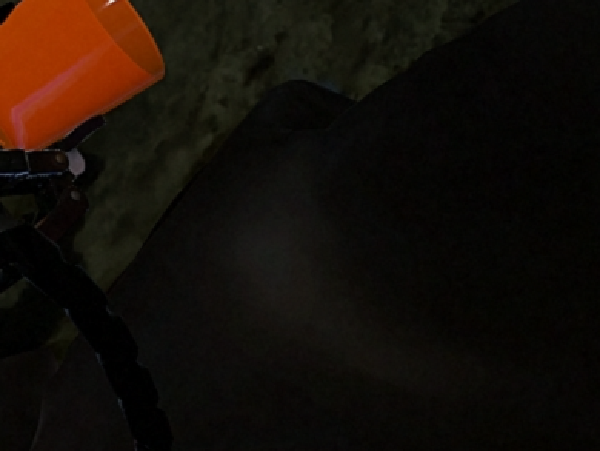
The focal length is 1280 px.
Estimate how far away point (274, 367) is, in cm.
63.0
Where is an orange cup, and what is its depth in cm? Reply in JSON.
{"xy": [36, 59], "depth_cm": 60.6}
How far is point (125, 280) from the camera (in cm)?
64.4
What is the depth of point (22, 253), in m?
0.315
